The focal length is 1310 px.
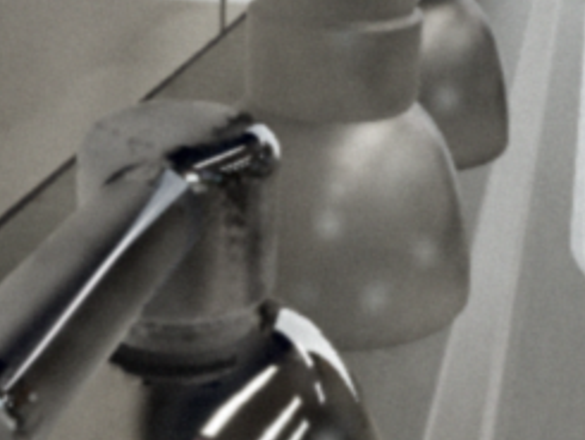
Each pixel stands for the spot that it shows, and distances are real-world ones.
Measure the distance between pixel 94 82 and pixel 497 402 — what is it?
6.12 inches

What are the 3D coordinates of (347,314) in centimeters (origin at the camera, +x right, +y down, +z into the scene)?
(1.0, 1.7, 23.7)

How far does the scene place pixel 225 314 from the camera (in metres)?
0.148

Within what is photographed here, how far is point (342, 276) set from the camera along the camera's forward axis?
23.5 cm

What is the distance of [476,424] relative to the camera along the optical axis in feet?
0.751

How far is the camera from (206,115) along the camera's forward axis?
14.8 cm

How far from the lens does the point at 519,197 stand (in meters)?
0.335

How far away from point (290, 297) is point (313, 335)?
0.248 feet

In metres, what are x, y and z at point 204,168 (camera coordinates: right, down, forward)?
(-0.009, -0.005, 0.141)

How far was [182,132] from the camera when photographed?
5.66 inches

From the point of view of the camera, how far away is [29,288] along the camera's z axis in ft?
0.364

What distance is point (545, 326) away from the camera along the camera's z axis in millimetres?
271

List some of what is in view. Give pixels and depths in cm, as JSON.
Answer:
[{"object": "faucet handle", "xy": [201, 216], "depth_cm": 14.1}]

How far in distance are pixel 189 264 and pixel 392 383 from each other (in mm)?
93

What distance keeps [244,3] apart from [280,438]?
1.176 feet
